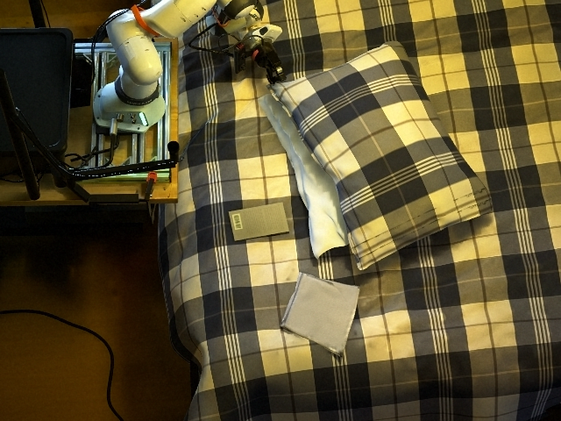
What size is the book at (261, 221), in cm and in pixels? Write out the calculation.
Actual size ≈ 16.8 cm
Opposite edges: (232, 227), (285, 217)
Size in the image = sqrt((285 - 232)^2 + (227 - 217)^2) = 54 px
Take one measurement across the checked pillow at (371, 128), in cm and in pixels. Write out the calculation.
Actual size ≈ 61.6 cm
Opposite edges: (340, 65), (426, 236)
Size in the image = sqrt((426 - 340)^2 + (236 - 65)^2) = 191 px
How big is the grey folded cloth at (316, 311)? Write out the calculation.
Actual size ≈ 20.2 cm
Opposite edges: (288, 303), (352, 322)
Size in the image = sqrt((352 - 288)^2 + (322 - 303)^2) = 67 px
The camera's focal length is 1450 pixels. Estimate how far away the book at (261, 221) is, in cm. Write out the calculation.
Distance = focal length * actual size / size in the image = 1450 * 16.8 / 54 = 451.1 cm
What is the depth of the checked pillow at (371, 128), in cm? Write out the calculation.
Distance = focal length * actual size / size in the image = 1450 * 61.6 / 191 = 467.6 cm
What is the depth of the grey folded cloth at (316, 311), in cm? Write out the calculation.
Distance = focal length * actual size / size in the image = 1450 * 20.2 / 67 = 437.2 cm
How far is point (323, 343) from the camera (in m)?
4.28
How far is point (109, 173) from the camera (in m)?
3.91
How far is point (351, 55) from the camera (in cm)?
481.8
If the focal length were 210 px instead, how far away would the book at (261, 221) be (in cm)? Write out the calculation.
Distance = focal length * actual size / size in the image = 210 * 16.8 / 54 = 65.3 cm
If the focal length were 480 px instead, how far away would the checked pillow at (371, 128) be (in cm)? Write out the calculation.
Distance = focal length * actual size / size in the image = 480 * 61.6 / 191 = 154.8 cm
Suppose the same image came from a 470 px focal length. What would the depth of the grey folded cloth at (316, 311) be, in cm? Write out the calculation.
Distance = focal length * actual size / size in the image = 470 * 20.2 / 67 = 141.7 cm
